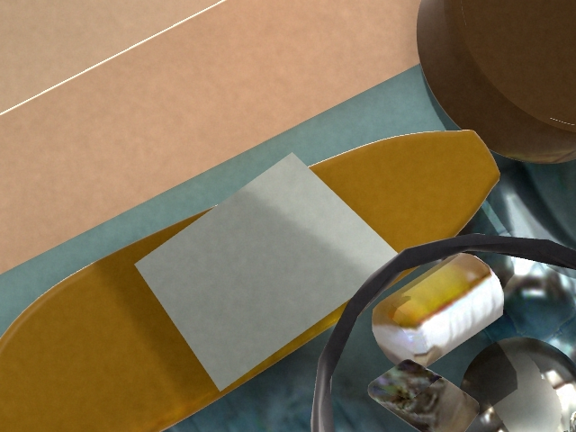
The flat light-grey square at (x=247, y=293) sits 503 millimeters from the camera.
distance from the flat light-grey square at (x=247, y=293) to pixel (x=103, y=285) is roughly 54 millimeters
From where the picture was taken, pixel (x=381, y=418) is about 552 millimeters away.
Of pixel (x=214, y=319) and pixel (x=553, y=54), the camera is closer to pixel (x=214, y=319).
Of pixel (x=103, y=285) and pixel (x=550, y=23), nearest the camera position is pixel (x=103, y=285).
The estimated depth of pixel (x=541, y=16) from the camera is 581 millimeters.
Pixel (x=490, y=230) is at a depth of 596 millimeters.
